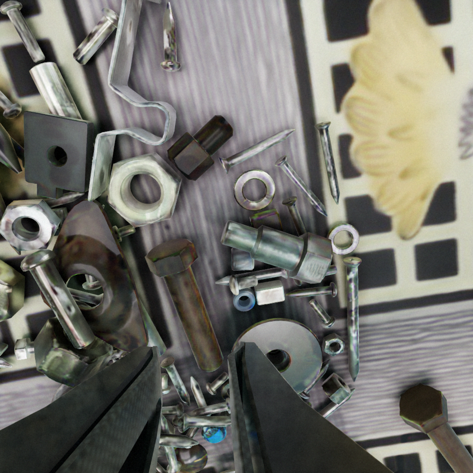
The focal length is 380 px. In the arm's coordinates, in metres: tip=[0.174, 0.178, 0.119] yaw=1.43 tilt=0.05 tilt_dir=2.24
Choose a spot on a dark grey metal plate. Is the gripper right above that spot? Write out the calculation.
Dark grey metal plate: pixel (45, 174)
Where the gripper would land: (209, 289)
Error right in the image ≈ -0.045 m
Error up in the image ≈ 0.041 m
Image right, in the arm's axes = (cos(yaw), sin(yaw)) = (cos(1.43), sin(1.43)) = (0.140, 0.990)
Image up, in the arm's axes = (-sin(yaw), cos(yaw)) = (-0.990, 0.140)
Move = error right × image right + error up × image up = -0.045 × (0.140, 0.990) + 0.041 × (-0.990, 0.140) = (-0.047, -0.039) m
New position = tip + move = (0.174, 0.178) + (-0.047, -0.039) = (0.127, 0.139) m
Distance to move = √((-0.047)² + (-0.039)²) = 0.061 m
Lined up (within 0.02 m)? 0.061 ≥ 0.02, so no
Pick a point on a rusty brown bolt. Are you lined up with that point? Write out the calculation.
Rusty brown bolt: pixel (173, 265)
Where the gripper would land: (209, 289)
Error right in the image ≈ -0.009 m
Error up in the image ≈ 0.015 m
Image right, in the arm's axes = (cos(yaw), sin(yaw)) = (cos(1.43), sin(1.43)) = (0.140, 0.990)
Image up, in the arm's axes = (-sin(yaw), cos(yaw)) = (-0.990, 0.140)
Move = error right × image right + error up × image up = -0.009 × (0.140, 0.990) + 0.015 × (-0.990, 0.140) = (-0.016, -0.007) m
New position = tip + move = (0.174, 0.178) + (-0.016, -0.007) = (0.158, 0.171) m
Distance to move = √((-0.016)² + (-0.007)²) = 0.017 m
Lined up (within 0.02 m)? 0.017 < 0.02, so yes
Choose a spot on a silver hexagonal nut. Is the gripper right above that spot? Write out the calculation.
Silver hexagonal nut: pixel (10, 228)
Where the gripper would land: (209, 289)
Error right in the image ≈ -0.056 m
Error up in the image ≈ 0.026 m
Image right, in the arm's axes = (cos(yaw), sin(yaw)) = (cos(1.43), sin(1.43)) = (0.140, 0.990)
Image up, in the arm's axes = (-sin(yaw), cos(yaw)) = (-0.990, 0.140)
Move = error right × image right + error up × image up = -0.056 × (0.140, 0.990) + 0.026 × (-0.990, 0.140) = (-0.034, -0.052) m
New position = tip + move = (0.174, 0.178) + (-0.034, -0.052) = (0.140, 0.126) m
Distance to move = √((-0.034)² + (-0.052)²) = 0.062 m
Lined up (within 0.02 m)? 0.062 ≥ 0.02, so no
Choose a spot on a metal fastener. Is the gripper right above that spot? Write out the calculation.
Metal fastener: pixel (354, 328)
Where the gripper would land: (209, 289)
Error right in the image ≈ 0.051 m
Error up in the image ≈ -0.014 m
Image right, in the arm's axes = (cos(yaw), sin(yaw)) = (cos(1.43), sin(1.43)) = (0.140, 0.990)
Image up, in the arm's axes = (-sin(yaw), cos(yaw)) = (-0.990, 0.140)
Move = error right × image right + error up × image up = 0.051 × (0.140, 0.990) + (-0.014) × (-0.990, 0.140) = (0.021, 0.049) m
New position = tip + move = (0.174, 0.178) + (0.021, 0.049) = (0.195, 0.227) m
Distance to move = √(0.021² + 0.049²) = 0.053 m
Lined up (within 0.02 m)? 0.053 ≥ 0.02, so no
